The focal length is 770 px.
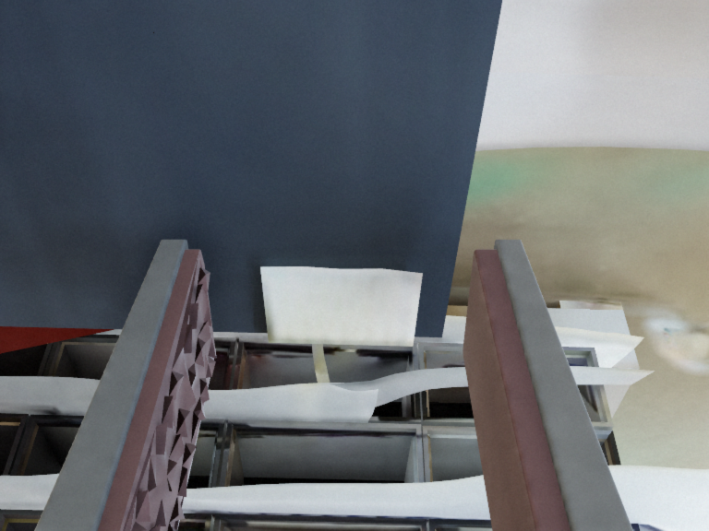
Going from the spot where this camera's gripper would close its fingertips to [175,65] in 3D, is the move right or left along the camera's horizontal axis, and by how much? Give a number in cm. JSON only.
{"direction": "left", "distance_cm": 1.9}

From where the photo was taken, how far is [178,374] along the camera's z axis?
0.089 meters

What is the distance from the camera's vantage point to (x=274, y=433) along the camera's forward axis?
2.835 feet

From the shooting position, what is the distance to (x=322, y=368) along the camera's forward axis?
0.867 m

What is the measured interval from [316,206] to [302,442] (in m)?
0.798

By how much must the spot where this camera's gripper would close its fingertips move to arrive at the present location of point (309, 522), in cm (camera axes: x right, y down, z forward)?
(-4.4, 25.7, 67.5)

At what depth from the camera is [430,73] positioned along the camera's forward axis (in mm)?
92

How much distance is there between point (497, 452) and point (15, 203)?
75mm

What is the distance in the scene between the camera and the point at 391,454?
0.897 metres

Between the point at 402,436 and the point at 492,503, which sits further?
the point at 402,436

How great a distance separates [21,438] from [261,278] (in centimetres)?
82.2

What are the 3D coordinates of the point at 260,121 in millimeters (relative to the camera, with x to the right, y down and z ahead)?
(-12, -18, 98)

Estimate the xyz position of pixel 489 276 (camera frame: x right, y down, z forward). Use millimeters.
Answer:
(17, 1, 99)

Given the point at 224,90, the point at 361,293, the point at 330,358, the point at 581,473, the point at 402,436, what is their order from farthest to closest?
the point at 330,358 → the point at 402,436 → the point at 361,293 → the point at 224,90 → the point at 581,473

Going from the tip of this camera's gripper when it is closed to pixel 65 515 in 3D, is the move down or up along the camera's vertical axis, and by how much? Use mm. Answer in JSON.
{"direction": "down", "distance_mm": 17}

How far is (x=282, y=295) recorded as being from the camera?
122 millimetres

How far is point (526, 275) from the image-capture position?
9.8cm

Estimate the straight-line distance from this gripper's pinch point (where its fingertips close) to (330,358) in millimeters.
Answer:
844

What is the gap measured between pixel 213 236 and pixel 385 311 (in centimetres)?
3.0

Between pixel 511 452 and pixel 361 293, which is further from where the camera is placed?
pixel 361 293

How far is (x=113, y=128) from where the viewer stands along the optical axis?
0.099 metres

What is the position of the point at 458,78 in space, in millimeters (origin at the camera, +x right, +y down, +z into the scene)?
(12, -22, 93)

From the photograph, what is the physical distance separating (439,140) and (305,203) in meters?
0.021

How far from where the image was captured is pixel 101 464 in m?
0.074

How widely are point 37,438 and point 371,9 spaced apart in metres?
0.873

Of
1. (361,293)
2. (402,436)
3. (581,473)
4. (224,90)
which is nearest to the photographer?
(581,473)
